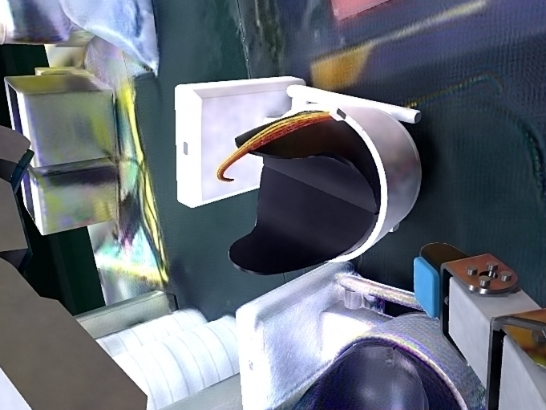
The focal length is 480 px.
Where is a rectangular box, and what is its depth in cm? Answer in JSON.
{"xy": [68, 128], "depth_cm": 82.0}
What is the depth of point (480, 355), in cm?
16.2
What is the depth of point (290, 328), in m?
0.396
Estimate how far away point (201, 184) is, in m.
0.393
